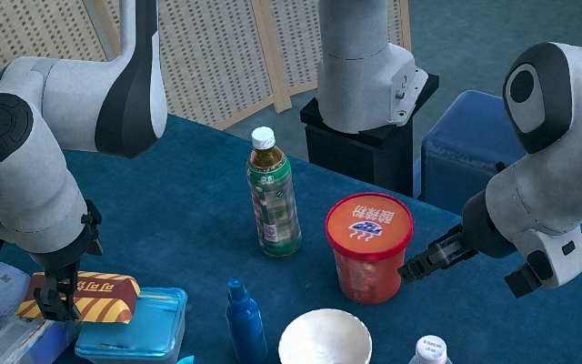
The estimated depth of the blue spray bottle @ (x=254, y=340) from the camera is 101.8 cm.
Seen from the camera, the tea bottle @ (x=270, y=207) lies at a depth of 111.6 cm.
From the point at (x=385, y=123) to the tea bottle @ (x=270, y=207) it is 33.6 cm.
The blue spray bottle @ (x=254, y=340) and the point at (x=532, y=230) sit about 39.7 cm from each other.
